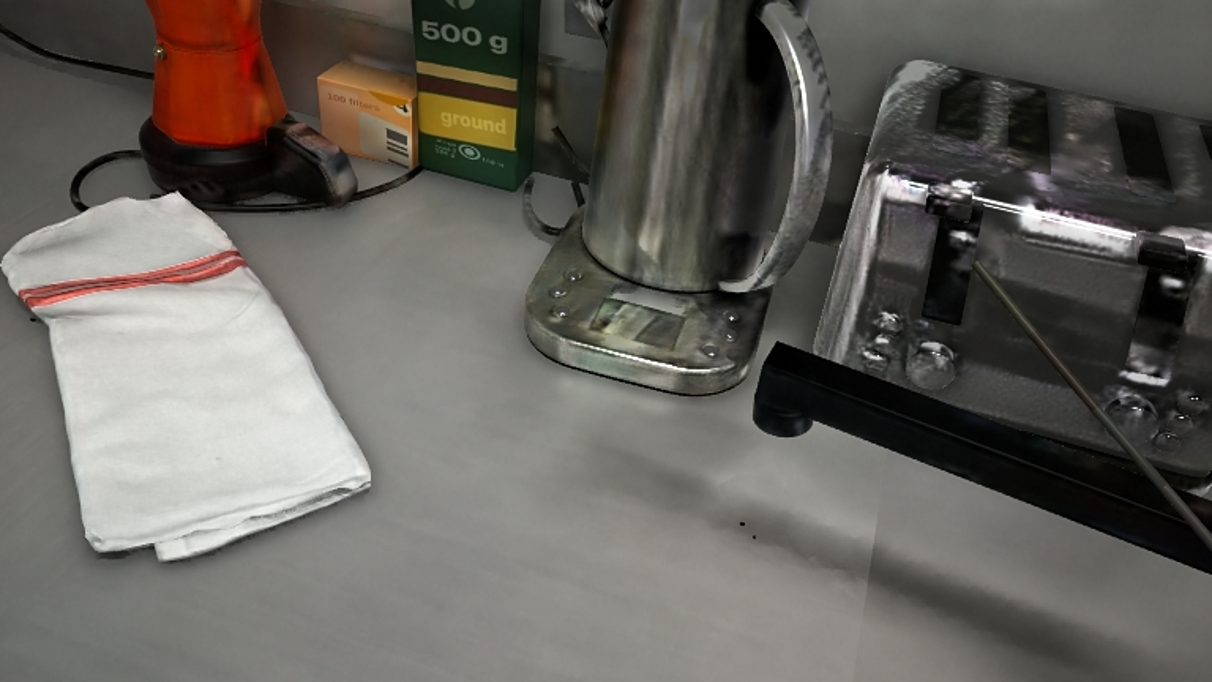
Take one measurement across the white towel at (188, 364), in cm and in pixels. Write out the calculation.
Actual size ≈ 14.5 cm
Edge pixels: (65, 412), (290, 325)
Size in the image = √((290 - 65)² + (412 - 325)²) = 241 px
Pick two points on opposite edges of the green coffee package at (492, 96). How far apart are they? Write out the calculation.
Actual size ≈ 10.1 cm
Edge pixels: (416, 96), (536, 96)
Size in the image = 536 - 416 = 120 px
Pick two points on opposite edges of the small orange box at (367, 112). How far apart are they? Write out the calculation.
Actual size ≈ 9.3 cm
Edge pixels: (319, 101), (418, 124)
Size in the image = √((418 - 319)² + (124 - 101)²) = 102 px
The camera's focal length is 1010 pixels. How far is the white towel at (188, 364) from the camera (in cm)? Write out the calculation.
Depth = focal length × actual size / size in the image = 1010 × 14.5 / 241 = 60.8 cm
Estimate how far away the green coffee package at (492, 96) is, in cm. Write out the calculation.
Depth = focal length × actual size / size in the image = 1010 × 10.1 / 120 = 85.0 cm
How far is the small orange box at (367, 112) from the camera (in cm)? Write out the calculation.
Depth = focal length × actual size / size in the image = 1010 × 9.3 / 102 = 92.1 cm
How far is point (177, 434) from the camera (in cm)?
59.6
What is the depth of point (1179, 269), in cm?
54.5
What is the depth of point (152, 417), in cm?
60.4
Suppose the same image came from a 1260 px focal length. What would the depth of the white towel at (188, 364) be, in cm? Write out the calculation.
Depth = focal length × actual size / size in the image = 1260 × 14.5 / 241 = 75.8 cm
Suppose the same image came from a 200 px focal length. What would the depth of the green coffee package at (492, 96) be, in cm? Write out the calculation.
Depth = focal length × actual size / size in the image = 200 × 10.1 / 120 = 16.8 cm
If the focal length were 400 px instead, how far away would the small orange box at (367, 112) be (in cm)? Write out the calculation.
Depth = focal length × actual size / size in the image = 400 × 9.3 / 102 = 36.5 cm
